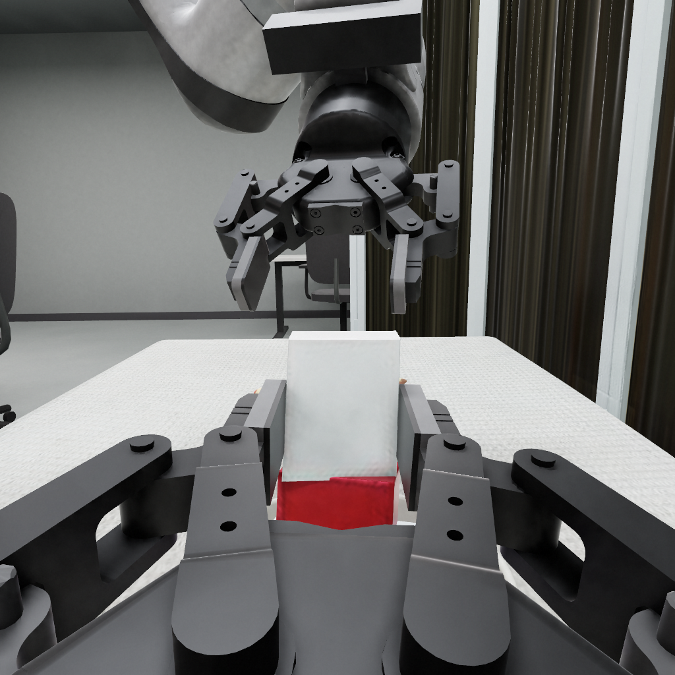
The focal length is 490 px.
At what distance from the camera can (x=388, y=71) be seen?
0.314 m

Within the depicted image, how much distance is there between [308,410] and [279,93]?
1.111ft

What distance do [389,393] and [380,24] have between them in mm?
225

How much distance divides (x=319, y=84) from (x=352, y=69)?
2.9 cm

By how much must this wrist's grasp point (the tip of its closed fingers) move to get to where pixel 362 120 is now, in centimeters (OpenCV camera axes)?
(1.3, -15.3, 13.6)

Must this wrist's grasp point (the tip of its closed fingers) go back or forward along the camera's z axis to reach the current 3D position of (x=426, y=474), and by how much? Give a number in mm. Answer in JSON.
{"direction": "back", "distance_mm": 62}

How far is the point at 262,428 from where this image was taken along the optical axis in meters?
0.119

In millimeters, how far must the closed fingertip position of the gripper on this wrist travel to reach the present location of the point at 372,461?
17

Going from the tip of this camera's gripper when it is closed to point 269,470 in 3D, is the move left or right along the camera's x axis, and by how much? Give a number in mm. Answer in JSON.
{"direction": "left", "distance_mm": 18}

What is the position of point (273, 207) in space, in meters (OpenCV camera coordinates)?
(-0.036, -0.073, 0.273)

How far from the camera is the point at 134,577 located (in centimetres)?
10.0

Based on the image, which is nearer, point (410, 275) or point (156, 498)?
point (156, 498)

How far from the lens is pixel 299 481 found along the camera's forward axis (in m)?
0.156

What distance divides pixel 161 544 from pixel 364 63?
0.278m

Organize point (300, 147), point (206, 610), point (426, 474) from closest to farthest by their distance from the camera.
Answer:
1. point (206, 610)
2. point (426, 474)
3. point (300, 147)

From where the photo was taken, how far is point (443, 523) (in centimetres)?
7.6

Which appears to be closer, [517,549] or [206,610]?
[206,610]

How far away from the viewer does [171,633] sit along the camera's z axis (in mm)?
62

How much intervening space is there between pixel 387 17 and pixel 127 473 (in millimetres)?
272

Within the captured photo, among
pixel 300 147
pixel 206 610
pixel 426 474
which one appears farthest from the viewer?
pixel 300 147

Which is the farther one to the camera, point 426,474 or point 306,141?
point 306,141

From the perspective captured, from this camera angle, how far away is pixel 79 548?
0.280 feet

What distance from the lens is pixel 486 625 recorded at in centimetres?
5.5

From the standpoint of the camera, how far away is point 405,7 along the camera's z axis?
10.63 inches

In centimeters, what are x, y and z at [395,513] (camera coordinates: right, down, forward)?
(1.9, 5.7, 15.7)

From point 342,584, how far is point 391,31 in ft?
0.945

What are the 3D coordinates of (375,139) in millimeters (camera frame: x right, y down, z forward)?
(23, -120, 295)
